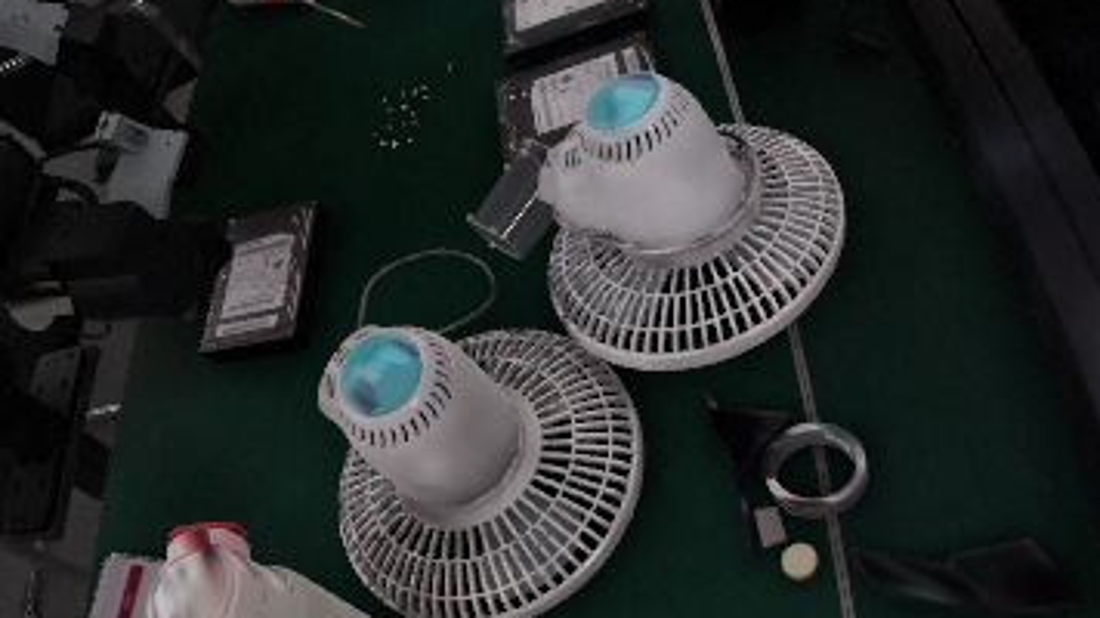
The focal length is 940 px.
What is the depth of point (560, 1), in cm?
88.0
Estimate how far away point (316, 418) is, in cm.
73.9
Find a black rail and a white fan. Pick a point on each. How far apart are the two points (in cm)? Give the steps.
Black rail: pixel (1061, 220), depth ≈ 50.8 cm
White fan: pixel (434, 443), depth ≈ 52.0 cm
Difference in the image plane ≈ 40.9 cm
Depth difference = 52.0 - 50.8 = 1.2 cm
Total distance = √(difference in the image plane² + depth difference²) = √(40.9² + 1.2²) = 40.9 cm
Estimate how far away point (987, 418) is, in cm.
51.6
